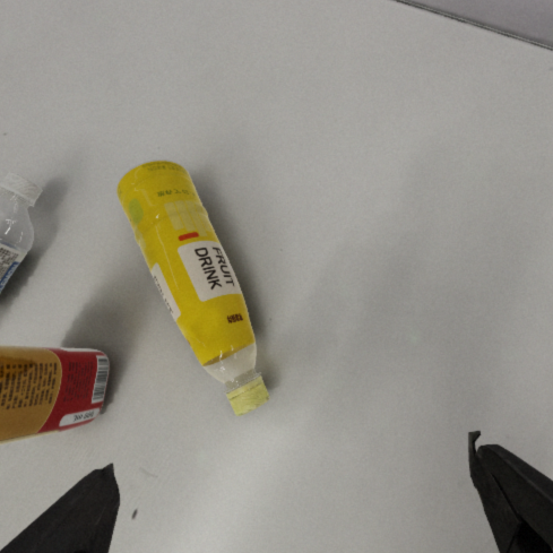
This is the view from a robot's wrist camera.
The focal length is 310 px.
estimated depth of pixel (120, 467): 0.27m
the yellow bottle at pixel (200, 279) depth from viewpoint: 0.24m
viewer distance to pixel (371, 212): 0.30m
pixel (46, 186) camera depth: 0.35m
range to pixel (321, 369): 0.27m
